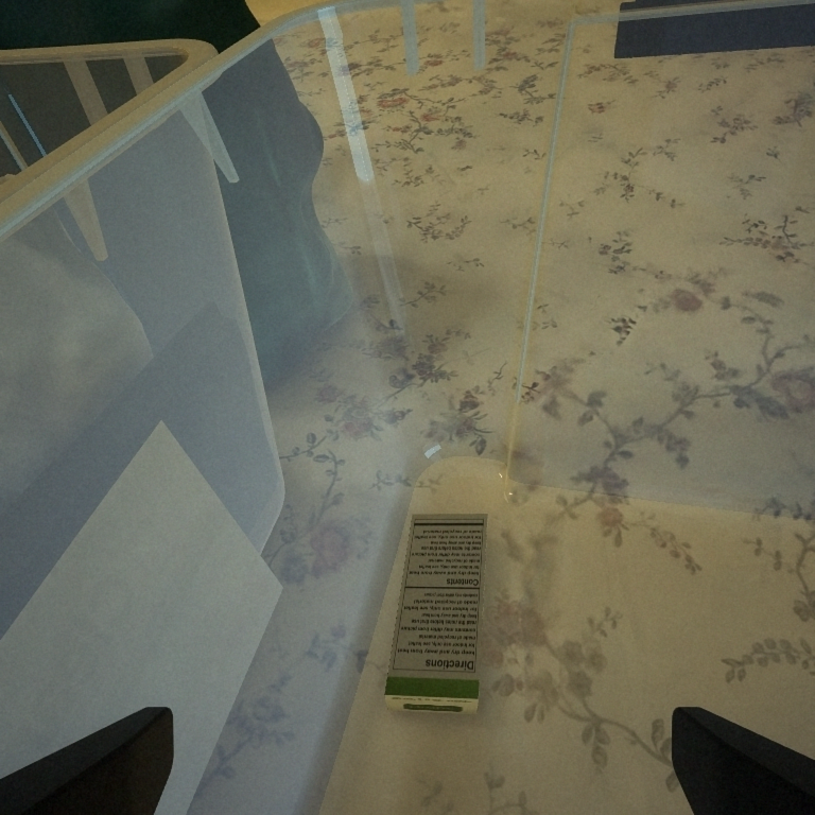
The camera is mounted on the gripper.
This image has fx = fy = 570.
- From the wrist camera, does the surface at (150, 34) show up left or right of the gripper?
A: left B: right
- A
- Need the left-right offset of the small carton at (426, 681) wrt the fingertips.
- Right 0.7cm
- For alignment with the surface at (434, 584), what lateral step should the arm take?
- Right 1.2cm
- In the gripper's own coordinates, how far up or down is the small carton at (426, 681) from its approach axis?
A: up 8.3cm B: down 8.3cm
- B
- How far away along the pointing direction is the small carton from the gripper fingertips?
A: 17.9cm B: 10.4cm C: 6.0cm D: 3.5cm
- A
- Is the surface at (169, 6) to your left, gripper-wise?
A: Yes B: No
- A
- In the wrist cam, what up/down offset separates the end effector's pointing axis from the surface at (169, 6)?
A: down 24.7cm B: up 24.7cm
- B
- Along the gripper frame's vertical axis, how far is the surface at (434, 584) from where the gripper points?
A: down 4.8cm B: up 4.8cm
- A
